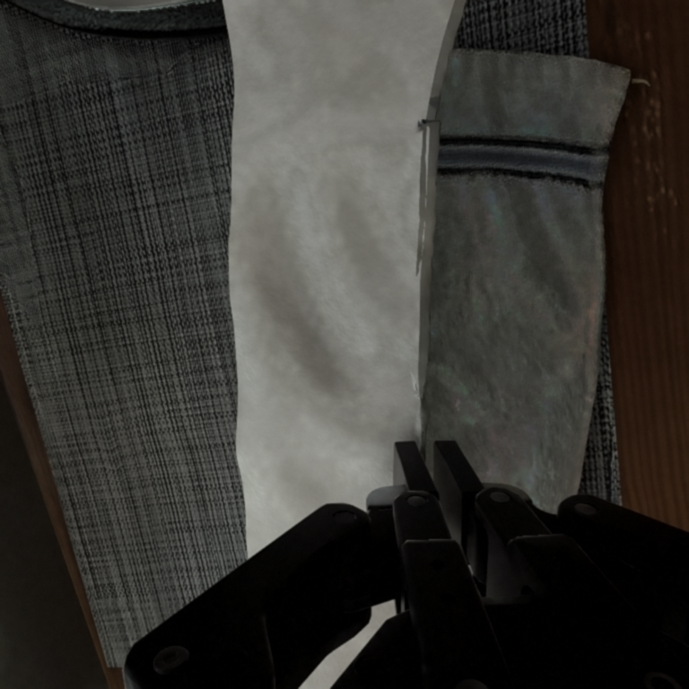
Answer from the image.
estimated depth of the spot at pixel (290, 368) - 17.9 cm
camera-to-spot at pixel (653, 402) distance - 24.7 cm
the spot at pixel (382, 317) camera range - 16.7 cm
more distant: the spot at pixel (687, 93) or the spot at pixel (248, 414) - The spot at pixel (687, 93)
